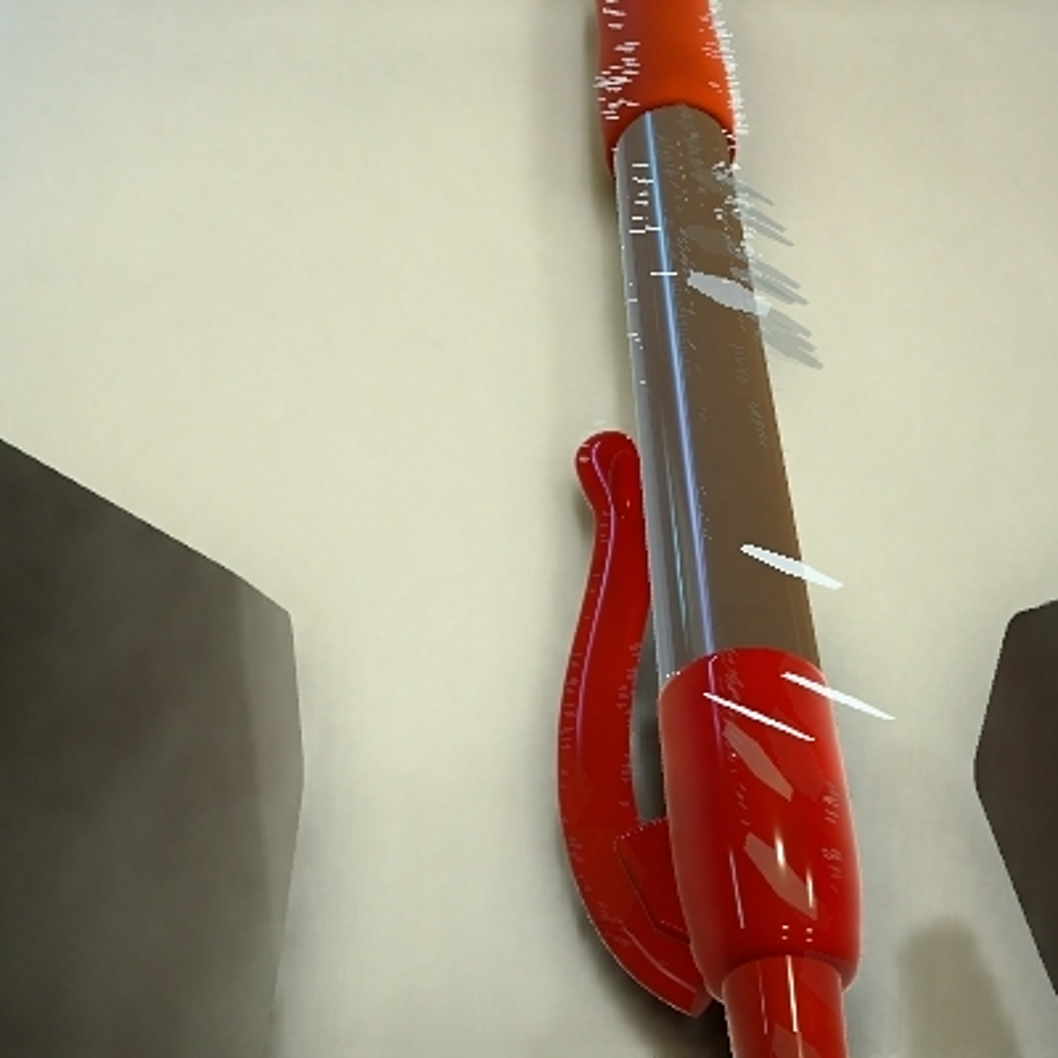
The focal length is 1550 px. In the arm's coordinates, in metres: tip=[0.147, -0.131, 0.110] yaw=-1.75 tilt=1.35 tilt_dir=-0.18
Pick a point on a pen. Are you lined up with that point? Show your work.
Pen: at (675, 517)
Where the gripper would land, going straight down: (629, 818)
Gap right in the image: about 0.005 m
Gap up in the image: about 0.019 m
Image right, in the arm's axes = (cos(yaw), sin(yaw)) = (cos(-1.75), sin(-1.75)) = (-0.178, -0.984)
Image up, in the arm's axes = (-sin(yaw), cos(yaw)) = (0.984, -0.178)
Move = gap right * image right + gap up * image up = 0.005 * (-0.178, -0.984) + 0.019 * (0.984, -0.178) = (0.018, -0.008) m
Target = tip + move = (0.147, -0.131) + (0.018, -0.008) = (0.165, -0.139) m
Distance to move = sqrt(0.018^2 + (-0.008)^2) = 0.01970 m
Lined up (within 0.02 m)? 0.01970 < 0.02, so yes
